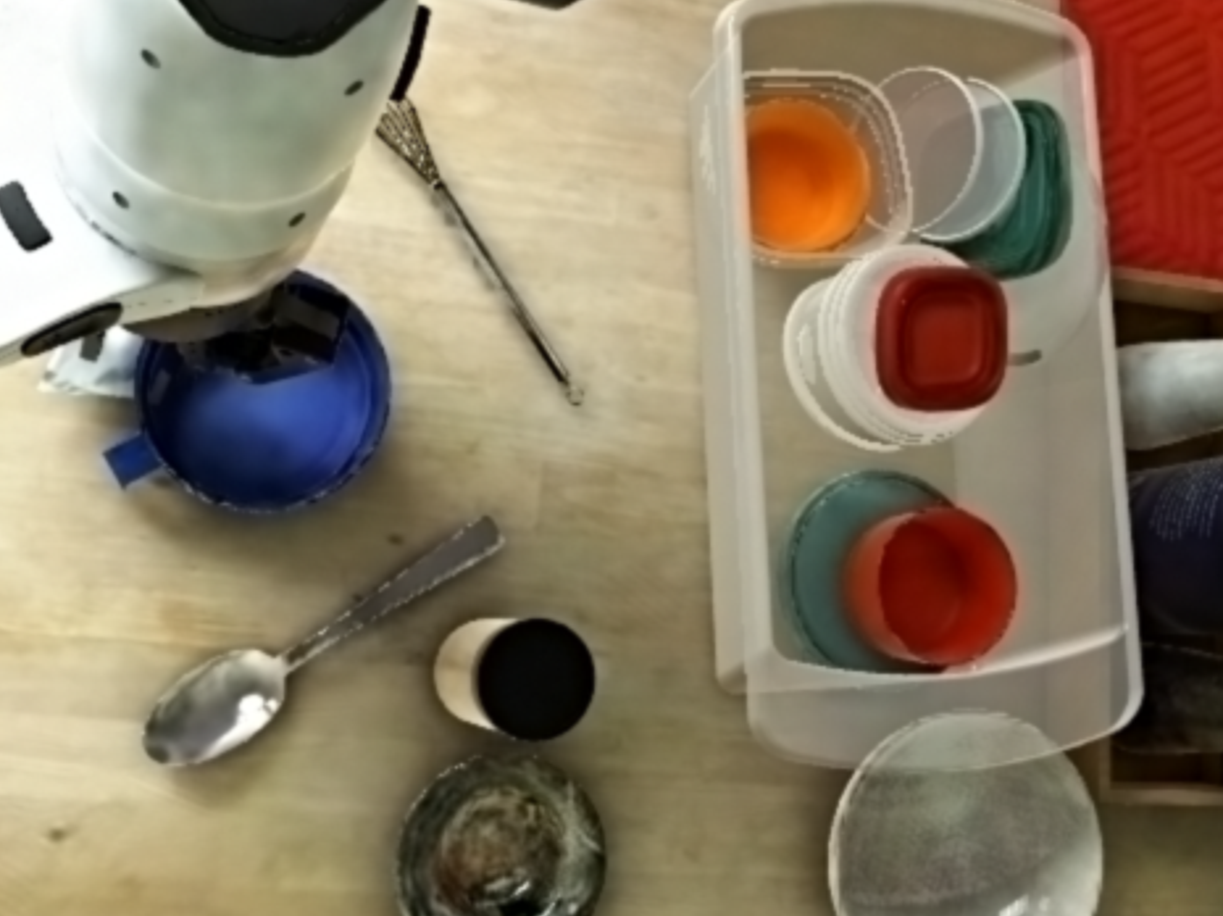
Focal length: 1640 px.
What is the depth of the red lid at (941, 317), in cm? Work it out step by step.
True size ≈ 6.8 cm
Opposite edges: (941, 265), (941, 412)
Size in the image = 412 - 265 = 147 px
Distance from the camera = focal length · true size / size in the image = 1640 · 6.8 / 147 = 75.9 cm
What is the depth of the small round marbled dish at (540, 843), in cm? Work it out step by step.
True size ≈ 9.6 cm
Opposite edges: (395, 864), (606, 864)
Size in the image = 606 - 395 = 211 px
Distance from the camera = focal length · true size / size in the image = 1640 · 9.6 / 211 = 74.6 cm
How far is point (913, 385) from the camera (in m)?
0.755
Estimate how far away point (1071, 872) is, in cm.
80.7
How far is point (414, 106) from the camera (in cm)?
78.8
